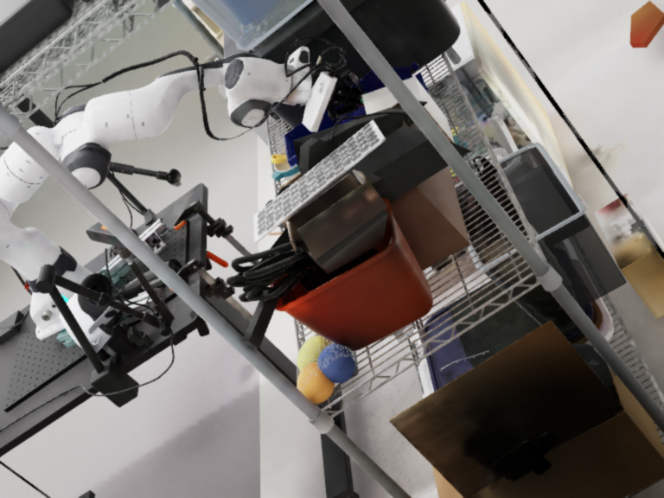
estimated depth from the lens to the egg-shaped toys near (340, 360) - 2.1 m
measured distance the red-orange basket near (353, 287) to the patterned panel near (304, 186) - 0.2 m
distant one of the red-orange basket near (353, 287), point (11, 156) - Point (11, 156)
